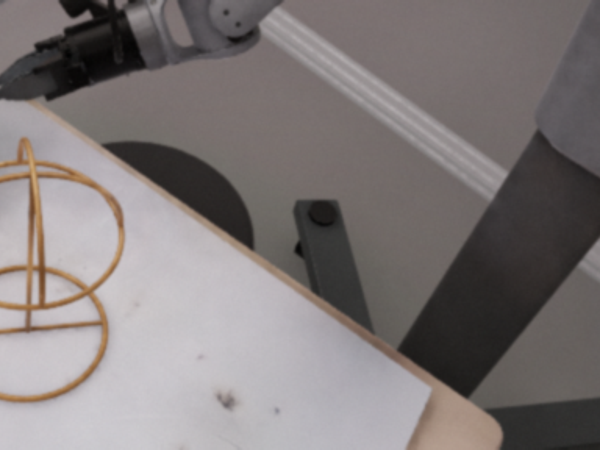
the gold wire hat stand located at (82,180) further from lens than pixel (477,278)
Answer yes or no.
no
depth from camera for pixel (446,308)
119 cm
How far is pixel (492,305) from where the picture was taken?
114 cm
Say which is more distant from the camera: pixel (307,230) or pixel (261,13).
pixel (307,230)
